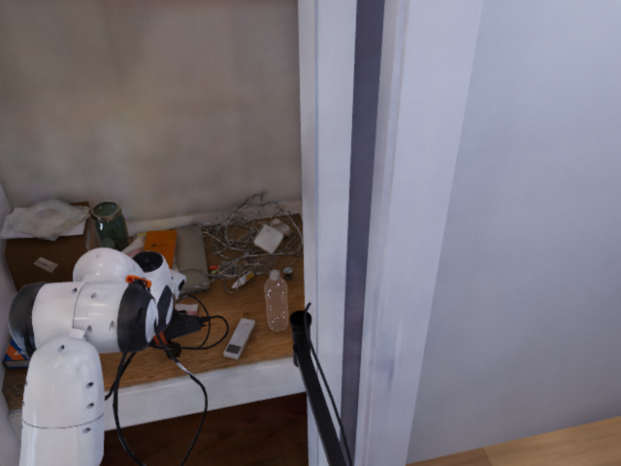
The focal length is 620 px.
The grey laptop @ column 196, row 258 — depth?
1.94 m

Which is farther from the spot the photo was taken from, the white remote control @ column 230, row 349 or the white power adapter @ column 271, row 238?
the white power adapter

i need the depth for the clear bottle @ column 277, row 288
1.63 m

Can you tell how far the crumpled paper packaging @ column 25, row 215 is from the camera?
1.82 m

Guess how far the green cylindrical container @ column 114, row 221 is from the lens.
1.89 m

Camera distance of the spot at column 601, row 107?
1.38 m

How far into the scene is the tangled white cables @ column 233, row 241, counting from the camera?
2.01 m

